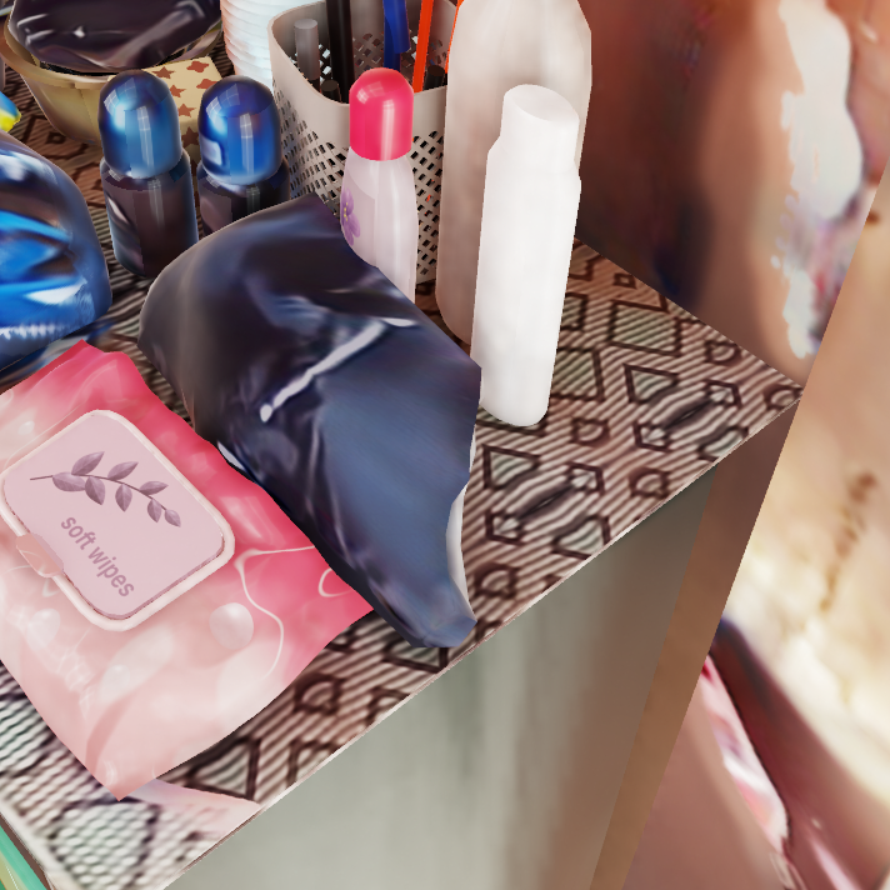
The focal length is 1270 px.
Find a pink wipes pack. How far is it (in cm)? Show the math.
Location: (141, 579)
Endpoints: (4, 664), (227, 463)
Span in pixels = sqrt((227 - 4)**2 + (664 - 463)**2) = 300 px
Actual span ~ 11.1 cm
Depth = focal length * actual span / span in pixels = 1270 * 11.1 / 300 = 47.0 cm
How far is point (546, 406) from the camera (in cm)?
56.9
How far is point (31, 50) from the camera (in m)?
0.669
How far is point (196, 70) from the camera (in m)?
0.666
